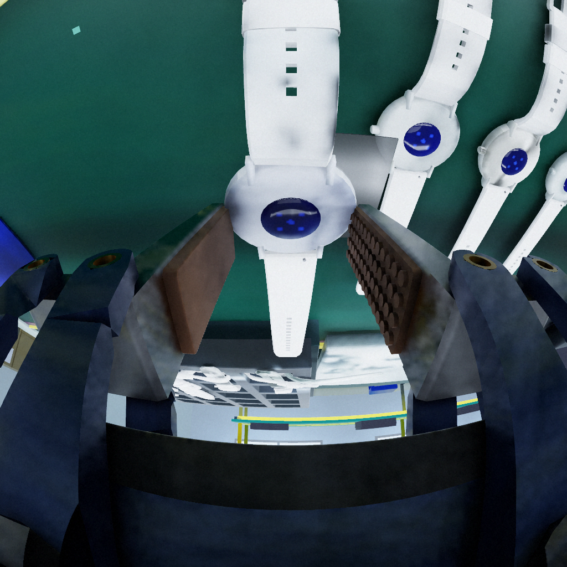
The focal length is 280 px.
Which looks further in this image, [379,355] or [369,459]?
[379,355]

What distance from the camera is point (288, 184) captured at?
3.08 inches

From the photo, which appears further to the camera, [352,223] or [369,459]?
[352,223]

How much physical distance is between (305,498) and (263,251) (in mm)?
97

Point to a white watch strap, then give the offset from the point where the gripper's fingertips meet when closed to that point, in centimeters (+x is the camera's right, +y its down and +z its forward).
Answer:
(284,314), offset (-0.2, 3.6, 5.3)

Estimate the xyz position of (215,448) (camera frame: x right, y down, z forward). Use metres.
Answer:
(-0.005, 0.012, 0.018)

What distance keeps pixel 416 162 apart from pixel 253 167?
0.097m

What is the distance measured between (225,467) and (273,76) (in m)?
0.069

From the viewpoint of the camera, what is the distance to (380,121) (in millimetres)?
109

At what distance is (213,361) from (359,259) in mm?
232

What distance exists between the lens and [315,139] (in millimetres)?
62

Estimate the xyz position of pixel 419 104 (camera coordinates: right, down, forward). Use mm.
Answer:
(60, -79, 95)

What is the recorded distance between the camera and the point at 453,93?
3.24 inches

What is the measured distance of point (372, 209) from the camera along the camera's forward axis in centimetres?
8.4

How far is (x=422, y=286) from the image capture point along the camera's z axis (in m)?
0.046

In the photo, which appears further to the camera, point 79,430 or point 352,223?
point 352,223

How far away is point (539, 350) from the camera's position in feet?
0.059

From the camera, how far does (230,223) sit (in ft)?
0.303
